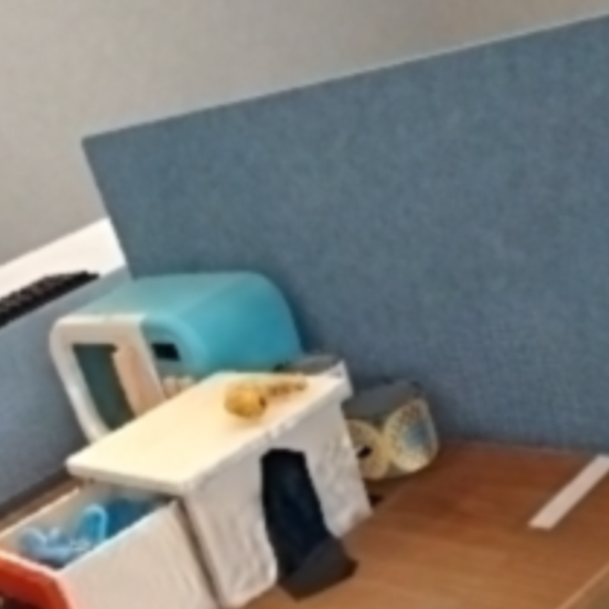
Q: distance camera the white drawer cabinet near <289, 525>
No need to be exact. Reply in plain English.
A: Roughly 0.78 m from the viewpoint.
Q: Tell me how far into the scene the spot at pixel <566, 144> sits, measured from the camera. No need to be exact. Reply in plain English.
A: Depth: 0.74 m.
Q: The spot at pixel <301, 339> vs the chicken wing toy near <240, 397>: is the first one nearer the camera?
A: no
Q: In this picture, how far from the camera is the spot at pixel <581, 412>? No need to be exact. Reply in plain English.
A: 0.81 m from the camera.
Q: Give me the depth of the spot at pixel <578, 112>. No need to be exact. Reply in plain English.
A: Somewhere near 0.72 m.
Q: Of the two, the spot at pixel <33, 505> and the spot at pixel <336, 461>, which one is farther back? Reply in plain English.
A: The spot at pixel <33, 505> sits farther back.
Q: Find out if the spot at pixel <505, 365> is farther than 0.7 m from the camera
A: yes
